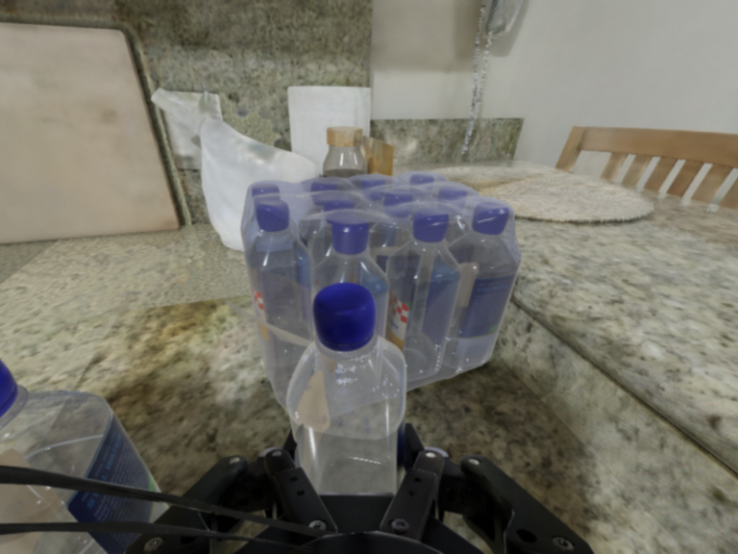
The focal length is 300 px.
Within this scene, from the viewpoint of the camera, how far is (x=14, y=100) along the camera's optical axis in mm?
469

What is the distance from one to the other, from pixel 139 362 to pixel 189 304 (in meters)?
0.114

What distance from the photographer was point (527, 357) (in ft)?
1.101

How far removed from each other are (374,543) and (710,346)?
29.2 cm

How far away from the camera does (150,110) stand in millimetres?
560

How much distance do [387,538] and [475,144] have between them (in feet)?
3.033

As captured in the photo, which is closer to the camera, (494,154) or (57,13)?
(57,13)

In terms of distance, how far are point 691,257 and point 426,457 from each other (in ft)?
1.344

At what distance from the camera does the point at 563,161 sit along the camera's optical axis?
85.5cm

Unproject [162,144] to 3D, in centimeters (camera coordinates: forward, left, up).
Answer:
(59.3, 43.7, 27.6)

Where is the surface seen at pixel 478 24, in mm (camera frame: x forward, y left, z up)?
(720, -243, 583)

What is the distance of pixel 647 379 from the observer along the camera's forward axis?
0.224 meters

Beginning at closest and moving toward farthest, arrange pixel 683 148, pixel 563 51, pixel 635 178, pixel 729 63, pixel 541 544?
pixel 541 544 < pixel 683 148 < pixel 635 178 < pixel 563 51 < pixel 729 63

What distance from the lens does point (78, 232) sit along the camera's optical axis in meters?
0.592

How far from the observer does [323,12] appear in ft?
1.924

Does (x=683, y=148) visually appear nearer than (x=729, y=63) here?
Yes

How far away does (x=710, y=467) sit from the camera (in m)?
0.208
